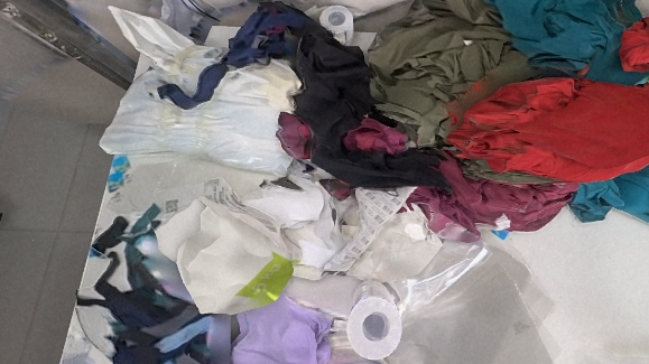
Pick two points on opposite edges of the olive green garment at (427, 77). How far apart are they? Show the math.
True size ≈ 34.5 cm
Opposite edges: (381, 113), (512, 12)
Apparent size = √((512 − 381)² + (113 − 12)²) = 165 px
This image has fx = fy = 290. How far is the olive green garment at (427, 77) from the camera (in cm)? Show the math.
Distance from the camera = focal length × true size ÷ apparent size = 290 × 34.5 ÷ 165 = 60.6 cm
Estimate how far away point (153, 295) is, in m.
0.60
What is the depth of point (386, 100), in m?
0.66
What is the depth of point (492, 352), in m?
0.59
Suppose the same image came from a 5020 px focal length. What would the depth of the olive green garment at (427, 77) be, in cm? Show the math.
Distance from the camera = focal length × true size ÷ apparent size = 5020 × 34.5 ÷ 165 = 1049.6 cm
